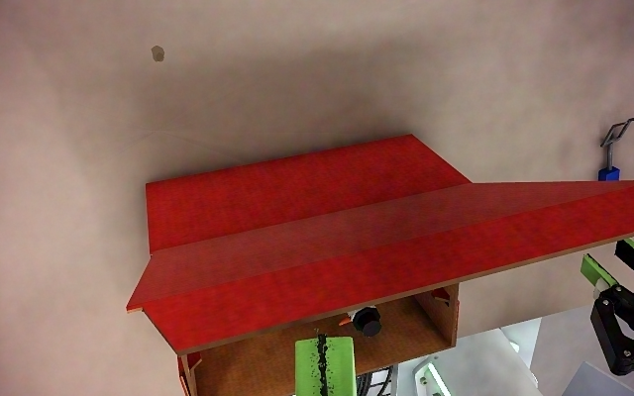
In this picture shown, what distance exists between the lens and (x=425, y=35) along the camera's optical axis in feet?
1.419

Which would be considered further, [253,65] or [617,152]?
[617,152]

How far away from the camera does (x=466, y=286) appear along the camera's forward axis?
0.584 metres

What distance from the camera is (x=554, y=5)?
45.5 cm

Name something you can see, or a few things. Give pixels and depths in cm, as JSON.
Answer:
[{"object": "blue-handled utensil", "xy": [609, 174], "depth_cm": 55.2}]

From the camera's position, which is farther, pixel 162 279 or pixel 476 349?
pixel 476 349

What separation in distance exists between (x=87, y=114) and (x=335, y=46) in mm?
190

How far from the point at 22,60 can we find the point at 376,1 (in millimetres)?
254

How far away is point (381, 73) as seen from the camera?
43.7cm

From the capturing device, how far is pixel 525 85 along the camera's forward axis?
0.485 meters

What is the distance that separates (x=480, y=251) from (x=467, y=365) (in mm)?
646

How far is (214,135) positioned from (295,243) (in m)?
0.194

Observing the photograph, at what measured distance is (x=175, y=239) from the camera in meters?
0.346

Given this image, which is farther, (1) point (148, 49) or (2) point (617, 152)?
(2) point (617, 152)

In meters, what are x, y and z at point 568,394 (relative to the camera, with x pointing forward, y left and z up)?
(1.318, -0.620, -0.485)

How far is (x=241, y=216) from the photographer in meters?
0.366

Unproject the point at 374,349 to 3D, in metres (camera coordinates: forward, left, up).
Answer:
(0.471, -0.051, -0.134)

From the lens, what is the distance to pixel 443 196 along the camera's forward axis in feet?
1.084
